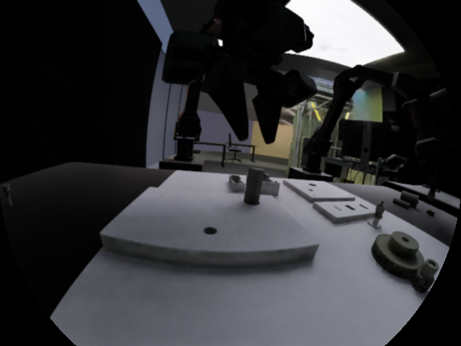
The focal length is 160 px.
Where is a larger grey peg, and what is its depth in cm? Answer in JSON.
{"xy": [251, 188], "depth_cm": 15.7}
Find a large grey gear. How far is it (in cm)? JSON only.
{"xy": [384, 249], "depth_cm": 7.8}
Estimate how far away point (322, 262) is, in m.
0.092
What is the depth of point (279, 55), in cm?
14.3
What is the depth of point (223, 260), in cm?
8.6
